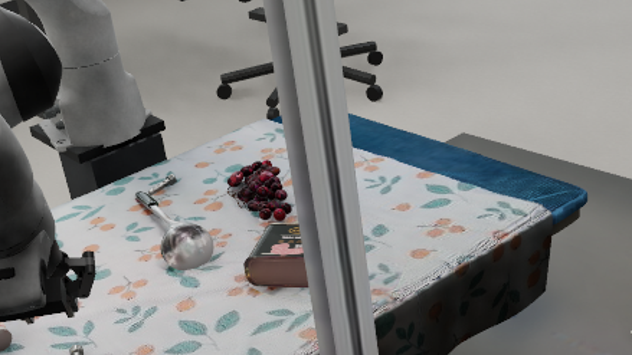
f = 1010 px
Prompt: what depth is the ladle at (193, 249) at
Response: Around 1.30 meters

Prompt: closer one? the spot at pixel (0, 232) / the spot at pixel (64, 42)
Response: The spot at pixel (0, 232)

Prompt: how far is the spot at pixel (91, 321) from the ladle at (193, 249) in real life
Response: Around 0.16 meters

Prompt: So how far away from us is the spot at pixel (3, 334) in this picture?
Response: Around 1.17 meters

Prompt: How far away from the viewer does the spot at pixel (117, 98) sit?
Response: Around 1.69 meters

